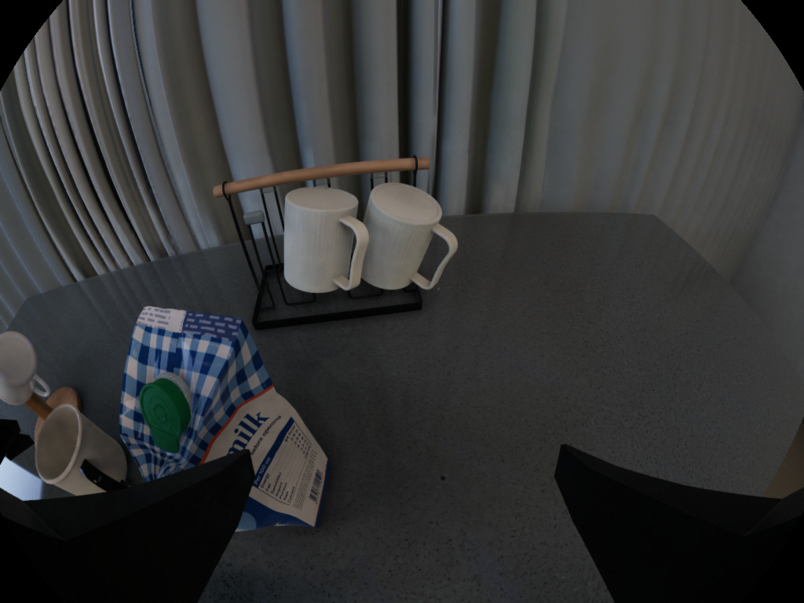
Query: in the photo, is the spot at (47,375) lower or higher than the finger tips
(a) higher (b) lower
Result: (a) higher
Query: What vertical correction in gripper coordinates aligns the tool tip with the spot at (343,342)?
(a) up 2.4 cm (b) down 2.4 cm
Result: (b) down 2.4 cm
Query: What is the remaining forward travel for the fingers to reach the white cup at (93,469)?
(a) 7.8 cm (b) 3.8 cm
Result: (a) 7.8 cm
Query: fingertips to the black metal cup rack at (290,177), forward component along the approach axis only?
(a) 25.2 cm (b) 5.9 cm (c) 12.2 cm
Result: (a) 25.2 cm
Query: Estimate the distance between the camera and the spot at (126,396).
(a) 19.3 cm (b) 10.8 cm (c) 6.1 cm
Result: (b) 10.8 cm
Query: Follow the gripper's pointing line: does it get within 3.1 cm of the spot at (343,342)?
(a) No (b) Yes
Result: (a) No
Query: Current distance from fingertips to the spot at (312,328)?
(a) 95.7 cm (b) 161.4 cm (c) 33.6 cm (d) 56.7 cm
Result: (c) 33.6 cm
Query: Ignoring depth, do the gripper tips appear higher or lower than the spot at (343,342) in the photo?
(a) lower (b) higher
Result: (a) lower
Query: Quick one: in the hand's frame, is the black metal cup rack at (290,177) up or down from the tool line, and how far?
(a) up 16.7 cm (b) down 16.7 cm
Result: (a) up 16.7 cm
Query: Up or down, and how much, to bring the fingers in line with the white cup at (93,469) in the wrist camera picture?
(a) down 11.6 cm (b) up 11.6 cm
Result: (a) down 11.6 cm
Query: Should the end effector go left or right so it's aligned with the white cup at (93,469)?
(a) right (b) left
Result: (b) left
